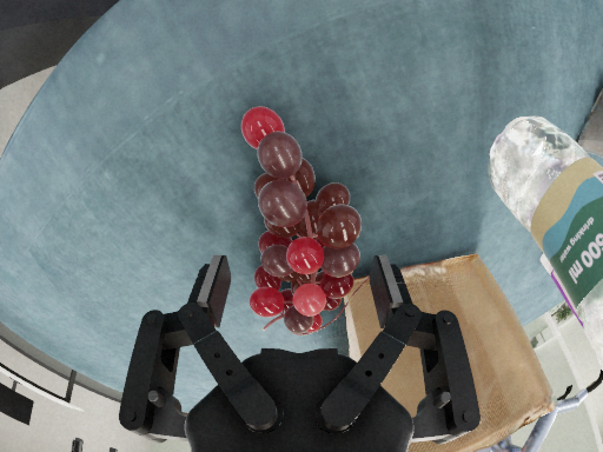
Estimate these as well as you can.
What's the distance between the grapes at (332, 241) and point (260, 244)? Use a full sentence. The estimated distance from point (260, 244) to the grapes at (332, 241) is 5.7cm.
which is nearer, point (485, 301) or the grapes at (332, 241)
Use a full sentence. In this photo, of point (485, 301) and the grapes at (332, 241), the one closer to the camera is the grapes at (332, 241).
From where the camera stands, is point (199, 311) or point (262, 248) closer? Use a full sentence. In the comparison between point (199, 311) and point (262, 248), the closer to the camera is point (199, 311).
Compute the depth of point (499, 352) in camera coordinates. Tell me briefly. The range from the camera to point (499, 352) is 13.7cm.
